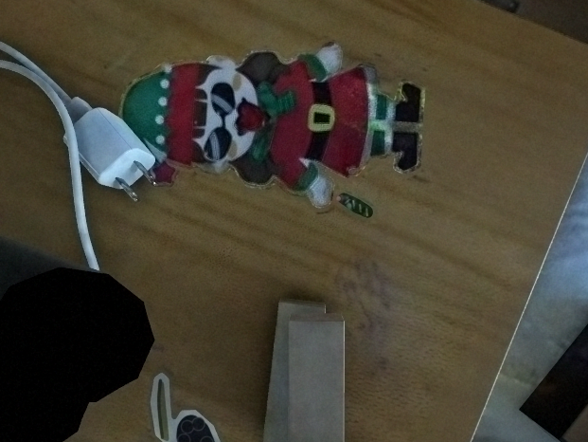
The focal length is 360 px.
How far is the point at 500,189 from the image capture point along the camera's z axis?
195mm

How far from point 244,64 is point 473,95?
5.08 inches

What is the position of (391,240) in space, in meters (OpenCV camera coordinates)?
(0.055, 0.011, 0.196)

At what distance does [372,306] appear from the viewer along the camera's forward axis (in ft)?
0.64

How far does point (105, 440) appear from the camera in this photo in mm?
196

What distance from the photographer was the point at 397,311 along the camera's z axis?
19.3cm

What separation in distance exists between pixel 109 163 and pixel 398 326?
6.69 inches

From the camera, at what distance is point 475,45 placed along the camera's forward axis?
0.657ft

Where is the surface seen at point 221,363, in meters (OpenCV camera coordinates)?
(-0.040, 0.080, 0.196)

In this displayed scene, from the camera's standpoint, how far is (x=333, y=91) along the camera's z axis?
0.664 feet

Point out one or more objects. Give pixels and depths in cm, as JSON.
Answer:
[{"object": "wooden blocks", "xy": [314, 367], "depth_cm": 15.1}]

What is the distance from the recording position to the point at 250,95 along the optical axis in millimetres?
204

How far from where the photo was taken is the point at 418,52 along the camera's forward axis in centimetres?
20.2

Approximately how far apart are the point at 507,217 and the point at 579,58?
3.84 inches

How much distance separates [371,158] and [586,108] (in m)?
0.12
